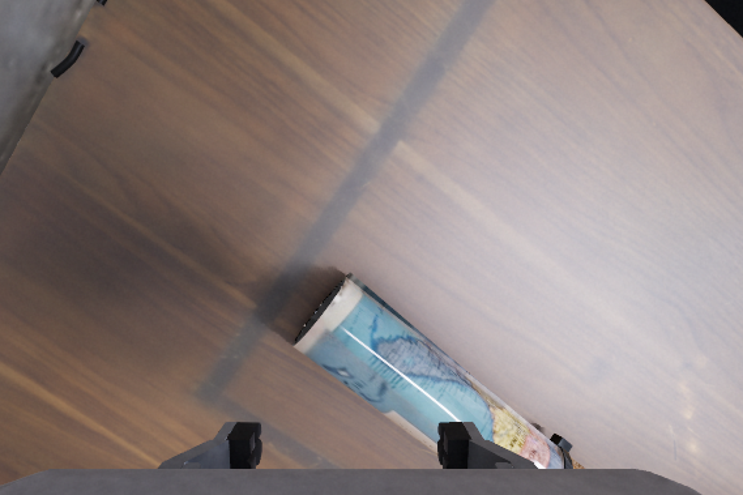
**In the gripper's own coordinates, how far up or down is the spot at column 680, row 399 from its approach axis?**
Down 5.9 cm

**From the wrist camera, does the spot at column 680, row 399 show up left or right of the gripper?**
Right

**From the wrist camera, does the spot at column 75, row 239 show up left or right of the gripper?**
Left

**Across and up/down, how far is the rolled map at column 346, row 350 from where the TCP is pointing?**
Left 0.4 cm and up 0.8 cm

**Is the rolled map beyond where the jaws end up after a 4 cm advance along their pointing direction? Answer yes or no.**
Yes

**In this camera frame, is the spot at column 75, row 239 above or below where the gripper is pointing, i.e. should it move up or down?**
Up

